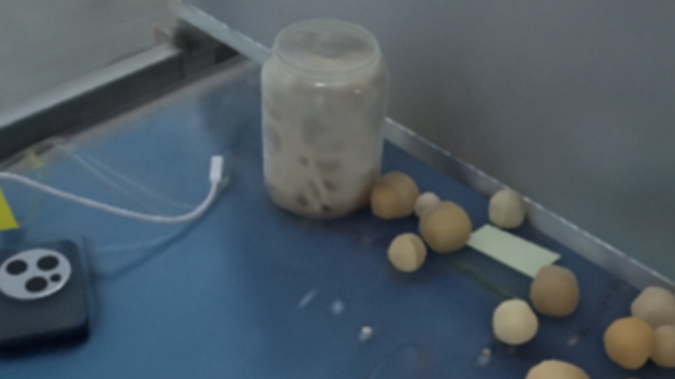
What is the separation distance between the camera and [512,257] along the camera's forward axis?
2.084 ft

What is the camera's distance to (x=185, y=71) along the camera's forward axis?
2.901 ft

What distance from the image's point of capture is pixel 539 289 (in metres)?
0.586

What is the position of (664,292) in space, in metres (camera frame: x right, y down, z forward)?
(0.204, 0.064, 0.582)

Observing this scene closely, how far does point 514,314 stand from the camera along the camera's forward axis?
561 mm

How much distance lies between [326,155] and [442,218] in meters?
0.088

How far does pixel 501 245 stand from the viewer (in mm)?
644

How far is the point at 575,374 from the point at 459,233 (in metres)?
0.142

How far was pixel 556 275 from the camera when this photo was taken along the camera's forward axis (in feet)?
1.920

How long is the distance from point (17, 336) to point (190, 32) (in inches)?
16.13

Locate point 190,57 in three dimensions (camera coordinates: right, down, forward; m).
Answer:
(-0.138, -0.124, 0.879)

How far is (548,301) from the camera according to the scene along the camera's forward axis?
58.4 cm

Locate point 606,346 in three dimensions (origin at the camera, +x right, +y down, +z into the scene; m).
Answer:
(0.164, 0.095, 0.567)

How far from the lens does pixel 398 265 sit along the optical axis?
0.613 meters

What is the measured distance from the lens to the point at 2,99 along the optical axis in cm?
221.7

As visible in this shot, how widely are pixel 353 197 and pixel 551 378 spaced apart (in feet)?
0.652

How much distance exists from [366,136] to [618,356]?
210 millimetres
